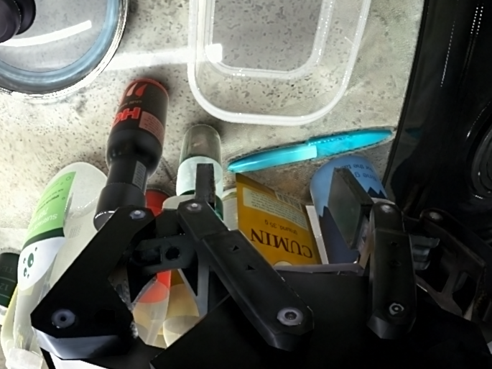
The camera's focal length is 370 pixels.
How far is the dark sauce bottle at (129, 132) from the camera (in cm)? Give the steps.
Real size ≈ 4.4 cm
Edges: (110, 128), (163, 141)
Size in pixels = sqrt((163 - 110)^2 + (141 - 128)^2) = 55 px
Distance from the camera = focal length * real size / size in pixels = 370 * 4.4 / 55 = 29.6 cm
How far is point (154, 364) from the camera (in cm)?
6.7
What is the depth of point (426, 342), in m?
0.07
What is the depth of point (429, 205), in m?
0.40
